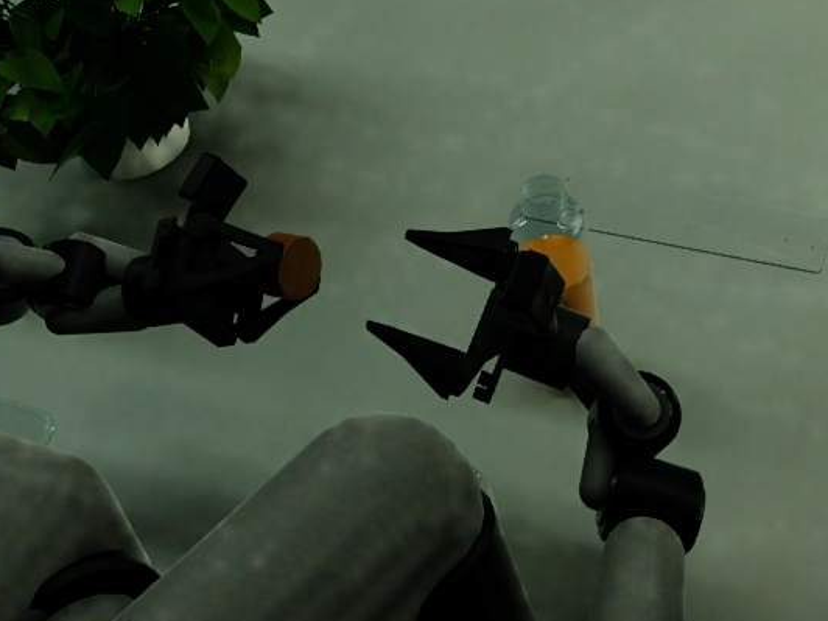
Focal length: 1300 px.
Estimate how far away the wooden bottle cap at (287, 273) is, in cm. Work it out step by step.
Physical span ≈ 4.8 cm
Edge pixels: (280, 298), (300, 235)
Span in pixels = √((300 - 280)² + (298 - 235)²) = 66 px
Distance from the camera = focal length × physical span / span in pixels = 1300 × 4.8 / 66 = 94.5 cm
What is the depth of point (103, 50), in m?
1.25
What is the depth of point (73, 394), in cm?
122.8
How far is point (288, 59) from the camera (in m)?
1.58
